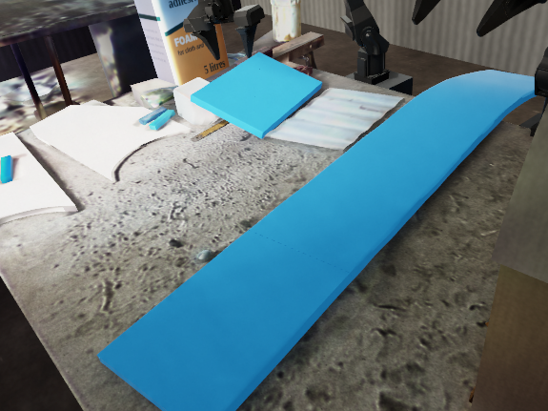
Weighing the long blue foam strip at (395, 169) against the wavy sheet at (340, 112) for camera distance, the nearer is the long blue foam strip.
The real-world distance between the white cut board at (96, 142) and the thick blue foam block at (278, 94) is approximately forty-two centimetres.
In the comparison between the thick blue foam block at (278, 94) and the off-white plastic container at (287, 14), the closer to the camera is the thick blue foam block.
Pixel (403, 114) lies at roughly ninety-eight centimetres from the camera.
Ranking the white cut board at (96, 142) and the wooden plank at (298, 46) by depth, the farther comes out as the wooden plank.
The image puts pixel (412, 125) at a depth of ninety-four centimetres.
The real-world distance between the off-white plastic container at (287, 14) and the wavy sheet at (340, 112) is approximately fifty centimetres.
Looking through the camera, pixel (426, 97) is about one hundred three centimetres away.
